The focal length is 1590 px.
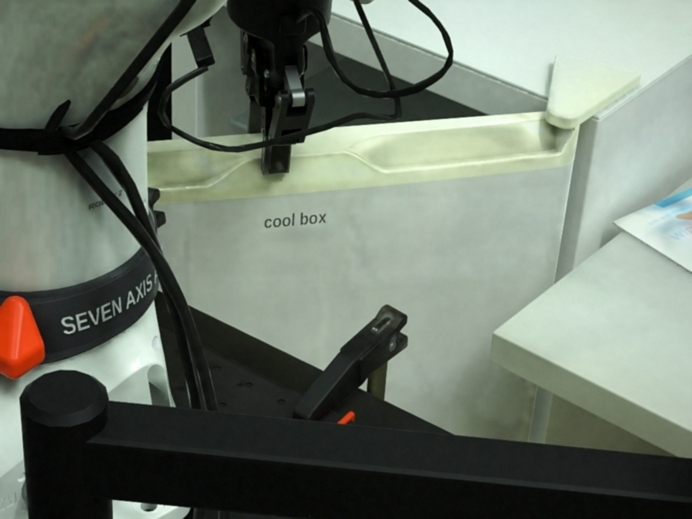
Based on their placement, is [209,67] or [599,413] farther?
[209,67]

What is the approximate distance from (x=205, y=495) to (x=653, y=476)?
126mm

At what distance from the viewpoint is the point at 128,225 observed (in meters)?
0.723

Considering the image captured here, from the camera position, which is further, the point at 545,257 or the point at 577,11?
the point at 577,11

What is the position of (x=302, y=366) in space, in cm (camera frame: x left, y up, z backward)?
(2.8, -6.8, -101.0)

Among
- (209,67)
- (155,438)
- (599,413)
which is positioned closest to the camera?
(155,438)

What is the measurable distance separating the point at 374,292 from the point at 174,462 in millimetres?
867

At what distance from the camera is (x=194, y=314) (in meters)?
1.050

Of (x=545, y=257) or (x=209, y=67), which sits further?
(x=209, y=67)

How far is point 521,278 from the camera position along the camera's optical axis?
134.3 centimetres

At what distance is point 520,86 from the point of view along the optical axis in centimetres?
133.0

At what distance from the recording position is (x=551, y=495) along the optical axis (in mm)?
439

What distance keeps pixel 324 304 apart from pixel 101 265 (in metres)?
0.557

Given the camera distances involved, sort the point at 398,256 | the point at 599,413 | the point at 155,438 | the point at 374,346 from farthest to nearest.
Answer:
the point at 398,256 > the point at 599,413 > the point at 374,346 > the point at 155,438

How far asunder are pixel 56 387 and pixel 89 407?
0.013 meters

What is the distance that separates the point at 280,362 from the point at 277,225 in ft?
0.820

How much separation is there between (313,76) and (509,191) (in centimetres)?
50.3

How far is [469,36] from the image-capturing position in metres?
1.400

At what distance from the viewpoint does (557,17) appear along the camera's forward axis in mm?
1442

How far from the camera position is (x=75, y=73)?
66.3 centimetres

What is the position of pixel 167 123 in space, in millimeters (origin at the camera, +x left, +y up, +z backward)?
(116, 88, -1027)

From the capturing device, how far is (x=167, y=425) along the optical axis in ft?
1.478

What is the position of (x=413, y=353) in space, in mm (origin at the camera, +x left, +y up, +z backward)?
(-57, -80, -1356)
